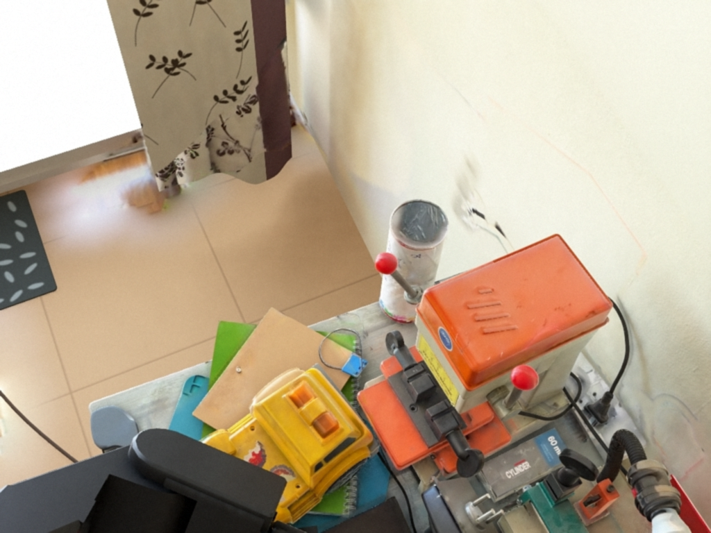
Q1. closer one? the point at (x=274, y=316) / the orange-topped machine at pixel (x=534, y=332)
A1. The orange-topped machine at pixel (x=534, y=332)

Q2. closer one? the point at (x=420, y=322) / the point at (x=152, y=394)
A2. The point at (x=420, y=322)

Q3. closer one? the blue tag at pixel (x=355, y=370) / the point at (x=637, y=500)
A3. The point at (x=637, y=500)

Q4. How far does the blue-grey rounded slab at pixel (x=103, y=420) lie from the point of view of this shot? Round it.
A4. Approximately 114 centimeters

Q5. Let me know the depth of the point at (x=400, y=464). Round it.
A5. Approximately 105 centimeters

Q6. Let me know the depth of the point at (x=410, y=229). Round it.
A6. Approximately 108 centimeters

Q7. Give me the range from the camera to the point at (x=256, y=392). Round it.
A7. Approximately 115 centimeters

